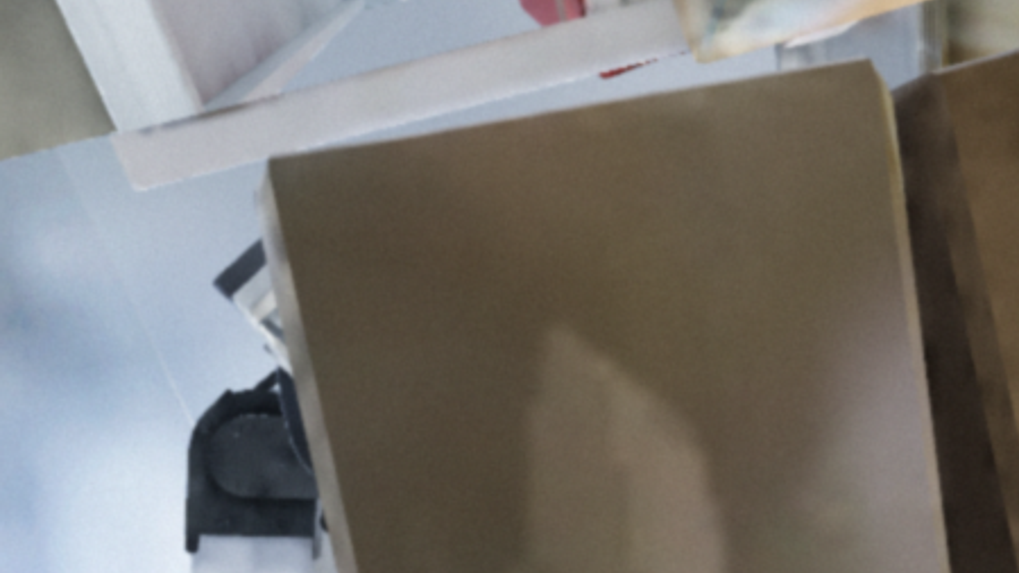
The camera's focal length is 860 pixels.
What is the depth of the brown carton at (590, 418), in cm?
8.3
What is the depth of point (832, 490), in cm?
8.4
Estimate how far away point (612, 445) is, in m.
0.08
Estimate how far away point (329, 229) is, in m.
0.08
